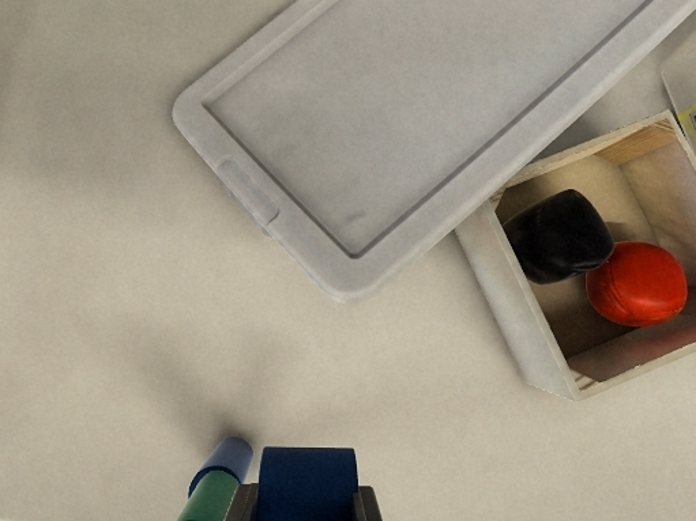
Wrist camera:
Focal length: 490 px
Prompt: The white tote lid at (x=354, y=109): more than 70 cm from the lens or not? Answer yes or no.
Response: no

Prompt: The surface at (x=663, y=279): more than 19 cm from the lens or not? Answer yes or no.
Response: yes

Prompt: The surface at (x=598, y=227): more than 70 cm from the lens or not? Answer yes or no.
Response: no

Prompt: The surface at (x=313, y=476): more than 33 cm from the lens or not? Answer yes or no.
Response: no

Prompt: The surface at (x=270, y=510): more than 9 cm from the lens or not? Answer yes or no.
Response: yes

